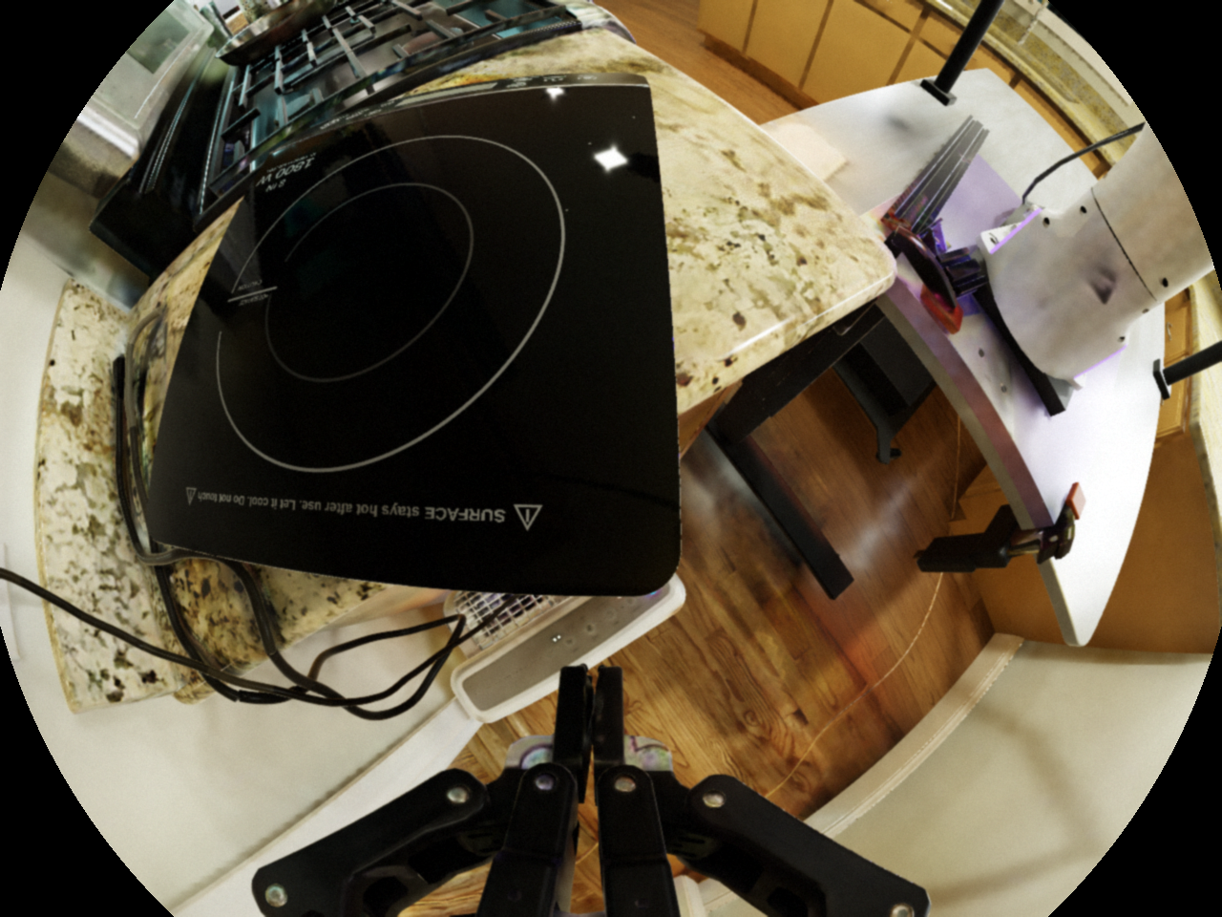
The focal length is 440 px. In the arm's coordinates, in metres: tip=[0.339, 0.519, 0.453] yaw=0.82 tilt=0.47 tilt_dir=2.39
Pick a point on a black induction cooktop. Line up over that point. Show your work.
Black induction cooktop: at (467, 295)
Spot straight below the gripper: (608, 580)
Gap right in the image ~ -0.055 m
Gap up in the image ~ 0.146 m
Image right, in the arm's axes = (cos(yaw), sin(yaw)) = (cos(0.82), sin(0.82)) = (0.682, 0.731)
Image up, in the arm's axes = (-sin(yaw), cos(yaw)) = (-0.731, 0.682)
Move = gap right * image right + gap up * image up = -0.055 * (0.682, 0.731) + 0.146 * (-0.731, 0.682) = (-0.144, 0.059) m
Target = tip + move = (0.339, 0.519) + (-0.144, 0.059) = (0.195, 0.578) m
Length of the move = sqrt((-0.144)**2 + 0.059**2) = 0.156 m
Lined up already (within 0.02 m)? 0.156 >= 0.02, so no
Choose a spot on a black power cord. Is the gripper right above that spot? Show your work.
Black power cord: at (216, 673)
Spot straight below the gripper: (608, 580)
Gap right in the image ~ -0.238 m
Gap up in the image ~ -0.050 m
Image right, in the arm's axes = (cos(yaw), sin(yaw)) = (cos(0.82), sin(0.82)) = (0.682, 0.731)
Image up, in the arm's axes = (-sin(yaw), cos(yaw)) = (-0.731, 0.682)
Move = gap right * image right + gap up * image up = -0.238 * (0.682, 0.731) + (-0.050) * (-0.731, 0.682) = (-0.126, -0.208) m
Target = tip + move = (0.339, 0.519) + (-0.126, -0.208) = (0.213, 0.311) m
Length of the move = sqrt((-0.126)**2 + (-0.208)**2) = 0.243 m
Lined up (within 0.02 m)? 0.243 >= 0.02, so no
